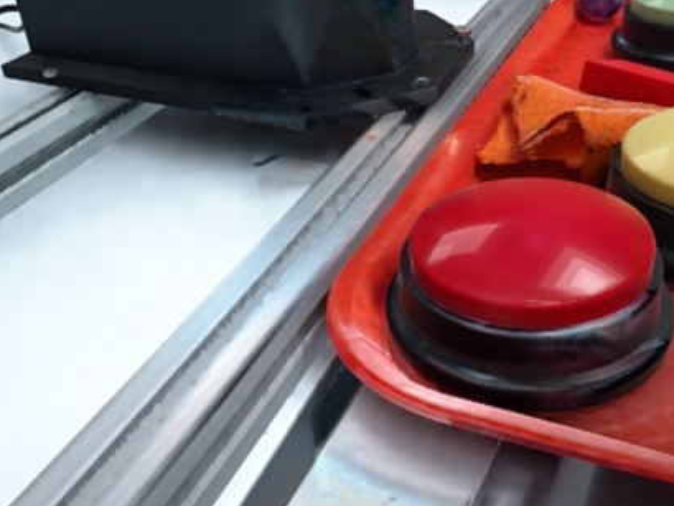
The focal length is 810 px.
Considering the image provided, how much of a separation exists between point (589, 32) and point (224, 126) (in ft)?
0.731

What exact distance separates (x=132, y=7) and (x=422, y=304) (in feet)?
0.785

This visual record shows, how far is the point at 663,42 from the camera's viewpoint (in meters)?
0.406

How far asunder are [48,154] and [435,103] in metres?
0.195

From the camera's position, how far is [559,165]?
0.347 metres

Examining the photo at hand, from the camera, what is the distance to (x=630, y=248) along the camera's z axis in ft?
0.747

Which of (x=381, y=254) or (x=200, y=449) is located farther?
(x=381, y=254)

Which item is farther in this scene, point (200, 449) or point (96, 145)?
point (96, 145)

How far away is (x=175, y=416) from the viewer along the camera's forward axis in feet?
0.693

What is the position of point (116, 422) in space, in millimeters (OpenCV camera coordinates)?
(-58, 45, 211)

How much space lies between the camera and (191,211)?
364 mm

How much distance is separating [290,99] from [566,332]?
0.192 m

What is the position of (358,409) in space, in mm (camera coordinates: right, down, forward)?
(6, 47, 244)

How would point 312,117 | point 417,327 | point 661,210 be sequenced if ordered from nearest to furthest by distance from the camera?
point 417,327 < point 661,210 < point 312,117

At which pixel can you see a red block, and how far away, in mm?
[638,88], 368 mm

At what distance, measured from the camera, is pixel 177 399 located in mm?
230

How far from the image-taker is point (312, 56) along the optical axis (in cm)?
36.2

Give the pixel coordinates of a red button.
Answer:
[500,256]

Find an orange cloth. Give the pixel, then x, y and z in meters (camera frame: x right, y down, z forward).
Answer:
(572, 119), at (0.093, -0.053, 0.322)

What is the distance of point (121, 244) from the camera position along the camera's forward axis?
345 mm
